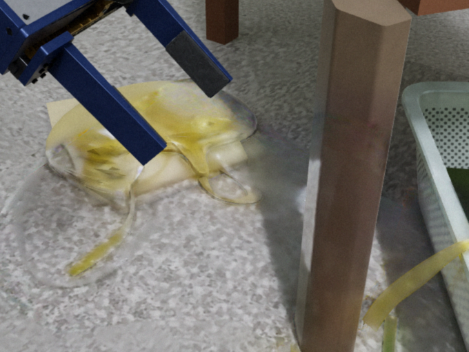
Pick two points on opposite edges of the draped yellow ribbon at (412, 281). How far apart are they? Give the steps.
Physical size ~ 12.4 cm
Edge pixels: (366, 323), (456, 243)
Size in the image = sqrt((456 - 366)**2 + (323 - 243)**2) = 120 px
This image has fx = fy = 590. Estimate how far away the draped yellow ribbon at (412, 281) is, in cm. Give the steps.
Depth = focal length * physical size / size in the image = 590 * 12.4 / 120 = 61.0 cm
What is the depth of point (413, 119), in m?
0.758
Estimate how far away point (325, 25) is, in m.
0.494
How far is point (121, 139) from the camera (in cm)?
38.5
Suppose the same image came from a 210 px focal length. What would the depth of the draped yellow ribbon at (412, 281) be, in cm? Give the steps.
Depth = focal length * physical size / size in the image = 210 * 12.4 / 120 = 21.7 cm
